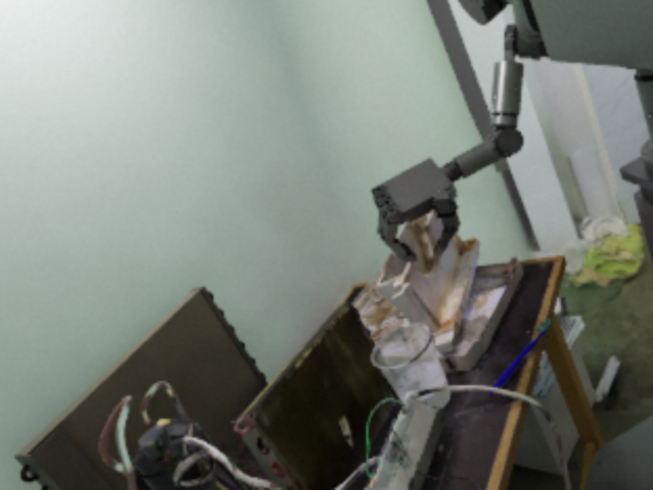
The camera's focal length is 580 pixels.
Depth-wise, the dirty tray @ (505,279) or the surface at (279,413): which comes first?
surface at (279,413)
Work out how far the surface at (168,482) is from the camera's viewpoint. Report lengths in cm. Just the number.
88.0
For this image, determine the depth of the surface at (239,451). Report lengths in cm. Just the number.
117.0
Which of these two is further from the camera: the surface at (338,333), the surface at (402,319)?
surface at (402,319)
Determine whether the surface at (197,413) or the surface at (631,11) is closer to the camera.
surface at (631,11)
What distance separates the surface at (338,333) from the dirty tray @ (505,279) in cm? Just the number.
44.0
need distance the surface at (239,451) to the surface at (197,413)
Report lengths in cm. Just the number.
12.5
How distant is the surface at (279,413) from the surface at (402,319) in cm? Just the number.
48.1
